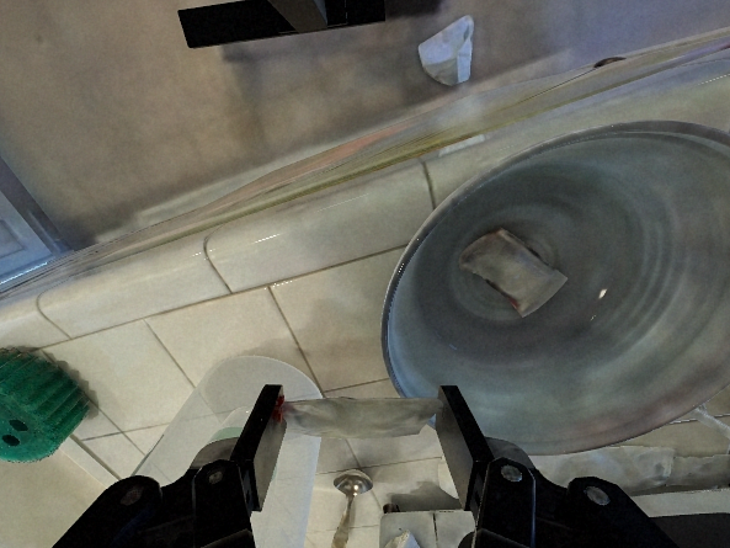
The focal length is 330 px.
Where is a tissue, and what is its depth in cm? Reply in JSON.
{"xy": [453, 46], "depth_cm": 84.5}
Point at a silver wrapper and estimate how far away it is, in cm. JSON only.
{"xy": [323, 414], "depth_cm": 12.8}
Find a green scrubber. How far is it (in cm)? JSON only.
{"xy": [42, 408], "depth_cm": 27.6}
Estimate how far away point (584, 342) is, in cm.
21.9
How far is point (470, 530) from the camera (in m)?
0.310
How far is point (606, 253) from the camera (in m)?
0.201
